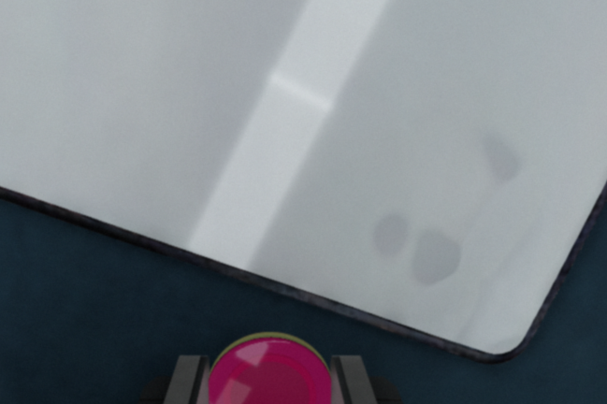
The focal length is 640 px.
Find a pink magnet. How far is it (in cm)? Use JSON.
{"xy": [269, 396], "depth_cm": 15.2}
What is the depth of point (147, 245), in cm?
19.0
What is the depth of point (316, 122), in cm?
17.9
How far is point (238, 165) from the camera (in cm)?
18.3
